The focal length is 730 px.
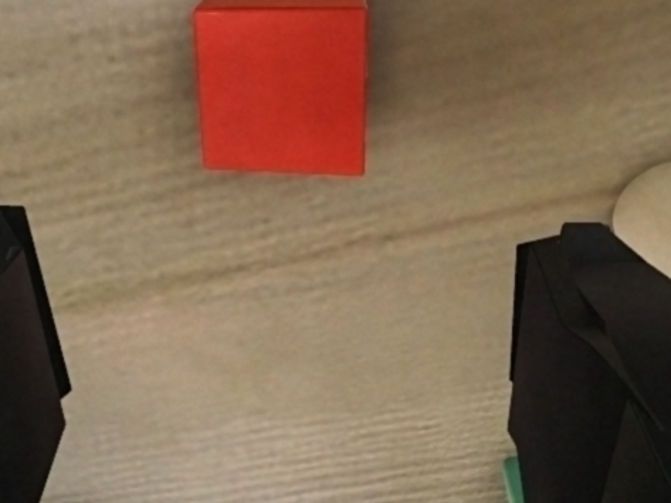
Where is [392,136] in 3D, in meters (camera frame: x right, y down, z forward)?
(0.012, -0.025, 0.159)

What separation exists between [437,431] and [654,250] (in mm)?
81

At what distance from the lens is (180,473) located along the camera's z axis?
210mm

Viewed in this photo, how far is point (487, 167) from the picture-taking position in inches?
6.42

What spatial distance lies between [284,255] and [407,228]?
3.0 centimetres

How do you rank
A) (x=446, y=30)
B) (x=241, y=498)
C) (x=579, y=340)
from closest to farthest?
(x=579, y=340) → (x=446, y=30) → (x=241, y=498)

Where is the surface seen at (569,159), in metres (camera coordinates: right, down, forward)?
(0.052, -0.021, 0.162)

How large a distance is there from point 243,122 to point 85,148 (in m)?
0.052

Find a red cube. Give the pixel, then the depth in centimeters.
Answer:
(295, 98), 12.4 centimeters

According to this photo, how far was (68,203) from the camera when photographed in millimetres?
167

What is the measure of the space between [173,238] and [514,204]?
0.080m

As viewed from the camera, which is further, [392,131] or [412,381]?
[412,381]

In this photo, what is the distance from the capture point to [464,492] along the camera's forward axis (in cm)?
21.4

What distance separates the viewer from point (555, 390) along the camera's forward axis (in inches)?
2.51

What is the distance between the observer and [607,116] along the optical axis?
0.157 metres

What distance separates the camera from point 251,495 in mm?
214

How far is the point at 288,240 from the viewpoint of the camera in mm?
172
